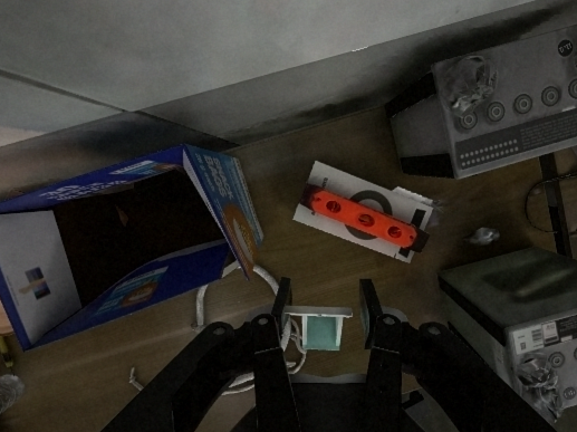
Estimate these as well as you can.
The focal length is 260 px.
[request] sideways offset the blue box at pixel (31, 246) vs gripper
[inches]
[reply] 13.6 in to the left
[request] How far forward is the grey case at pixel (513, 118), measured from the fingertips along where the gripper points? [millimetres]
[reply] 177 mm
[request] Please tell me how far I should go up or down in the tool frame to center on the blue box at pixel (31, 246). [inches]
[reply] 1.2 in down
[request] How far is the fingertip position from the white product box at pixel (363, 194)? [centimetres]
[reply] 31.0 cm
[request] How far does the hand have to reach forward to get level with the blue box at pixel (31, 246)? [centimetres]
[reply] 13.6 cm
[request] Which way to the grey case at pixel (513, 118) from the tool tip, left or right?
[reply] right
